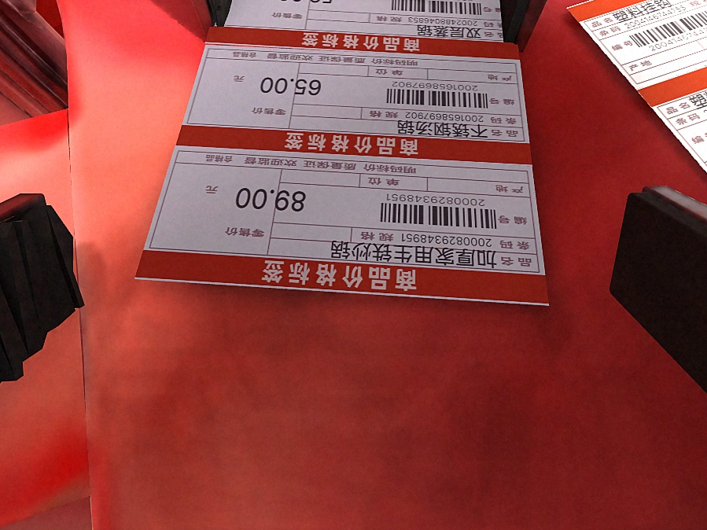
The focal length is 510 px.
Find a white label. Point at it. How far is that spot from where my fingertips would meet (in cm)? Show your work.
Where the fingertips would meet: at (346, 246), depth: about 8.8 cm
White label: at (336, 204), depth: about 12.6 cm
Forward = object depth - fingertip depth = 12.6 - 8.8 = 3.8 cm
Right of the fingertips: about -0.4 cm
Down from the fingertips: about -0.9 cm
Straight-line distance = sqrt(forward^2 + right^2 + down^2) = sqrt(3.8^2 + (-0.4)^2 + (-0.9)^2) = 3.9 cm
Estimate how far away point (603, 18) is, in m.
0.162
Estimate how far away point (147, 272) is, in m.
0.116
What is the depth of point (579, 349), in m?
0.113
